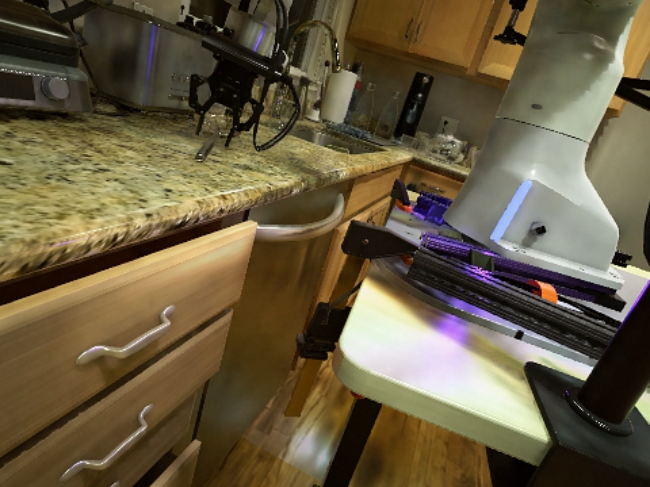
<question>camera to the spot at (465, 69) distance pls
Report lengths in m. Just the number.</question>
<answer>2.2</answer>
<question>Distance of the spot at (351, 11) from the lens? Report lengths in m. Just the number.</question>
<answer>2.3</answer>
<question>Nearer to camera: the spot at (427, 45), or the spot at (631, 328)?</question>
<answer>spot at (631, 328)</answer>
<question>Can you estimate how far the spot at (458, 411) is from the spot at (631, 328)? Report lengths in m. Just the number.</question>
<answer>0.1</answer>
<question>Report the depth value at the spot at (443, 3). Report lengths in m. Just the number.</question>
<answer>2.1</answer>
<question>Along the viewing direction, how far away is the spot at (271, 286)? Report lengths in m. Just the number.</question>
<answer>0.9</answer>
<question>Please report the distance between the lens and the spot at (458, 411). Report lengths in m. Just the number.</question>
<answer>0.2</answer>
